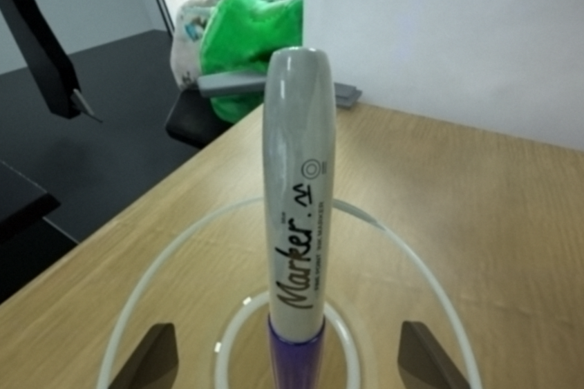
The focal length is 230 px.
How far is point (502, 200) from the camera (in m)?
0.212
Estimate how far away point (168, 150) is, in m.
1.504
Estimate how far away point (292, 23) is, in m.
0.565
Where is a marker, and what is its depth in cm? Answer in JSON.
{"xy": [310, 195], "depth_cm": 5.8}
